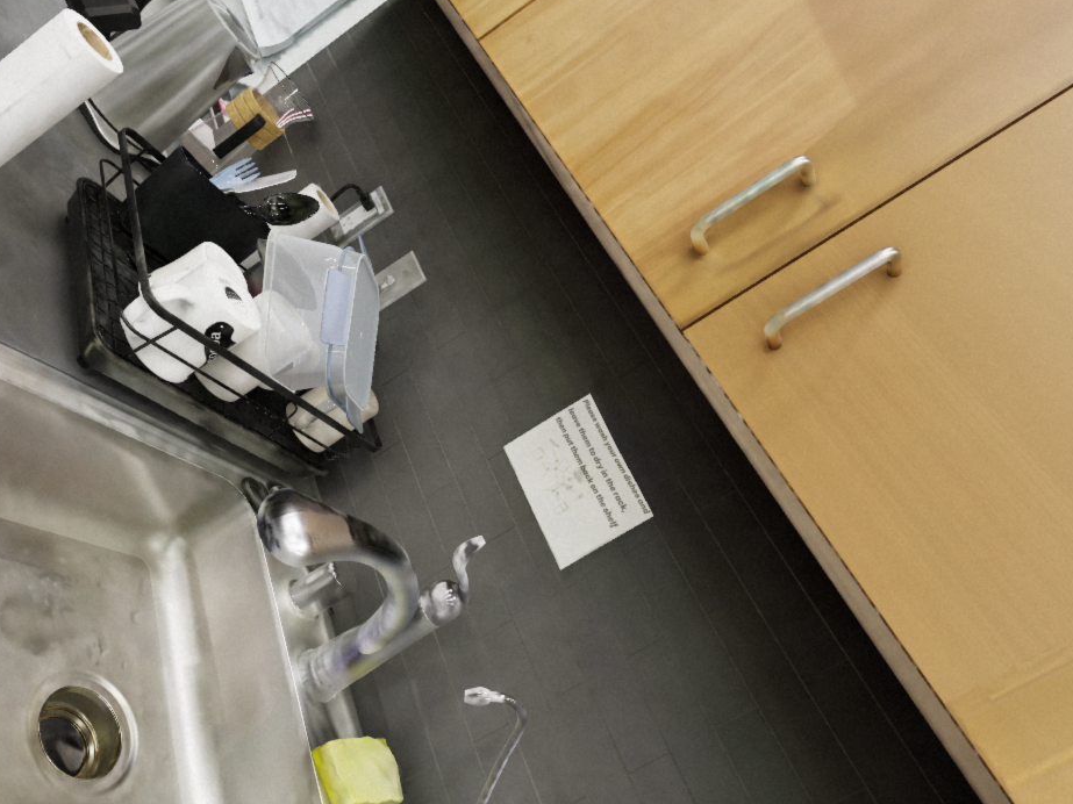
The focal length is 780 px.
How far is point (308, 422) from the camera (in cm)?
95.5
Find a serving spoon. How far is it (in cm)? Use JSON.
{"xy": [297, 203], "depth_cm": 101.1}
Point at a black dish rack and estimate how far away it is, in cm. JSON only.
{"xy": [321, 416], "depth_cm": 92.5}
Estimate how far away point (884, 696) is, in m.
0.72
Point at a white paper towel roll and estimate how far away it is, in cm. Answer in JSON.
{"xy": [57, 49], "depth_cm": 69.5}
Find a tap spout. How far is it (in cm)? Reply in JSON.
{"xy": [317, 536], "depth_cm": 59.3}
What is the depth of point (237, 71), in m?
1.12
